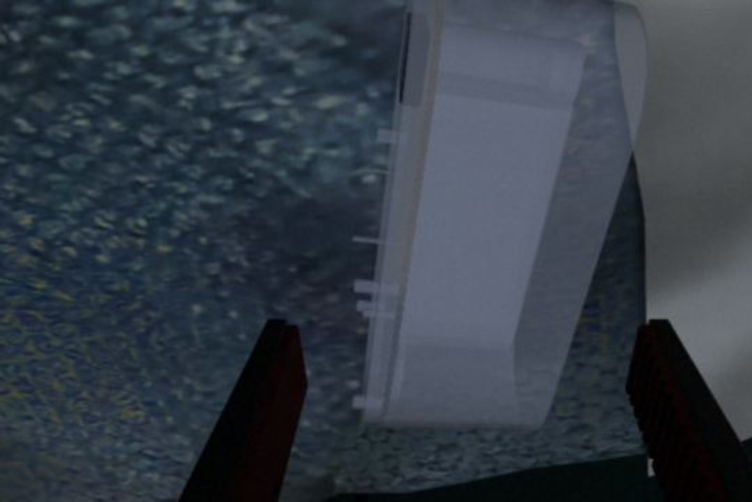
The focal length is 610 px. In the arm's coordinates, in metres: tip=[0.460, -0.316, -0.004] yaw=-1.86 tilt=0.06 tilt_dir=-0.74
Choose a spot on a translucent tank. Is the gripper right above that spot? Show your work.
Translucent tank: pixel (472, 75)
Spot straight below the gripper: (461, 278)
Gap right in the image ≈ 0.002 m
Gap up in the image ≈ 0.060 m
Image right, in the arm's axes = (cos(yaw), sin(yaw)) = (cos(-1.86), sin(-1.86)) = (-0.285, -0.958)
Image up, in the arm's axes = (-sin(yaw), cos(yaw)) = (0.958, -0.285)
Move = gap right · image right + gap up · image up = 0.002 · (-0.285, -0.958) + 0.060 · (0.958, -0.285) = (0.057, -0.019) m
Target = tip + move = (0.460, -0.316) + (0.057, -0.019) = (0.517, -0.335) m
Length of the move = √(0.057² + (-0.019)²) = 0.060 m
Lined up (within 0.02 m)? 0.060 ≥ 0.02, so no
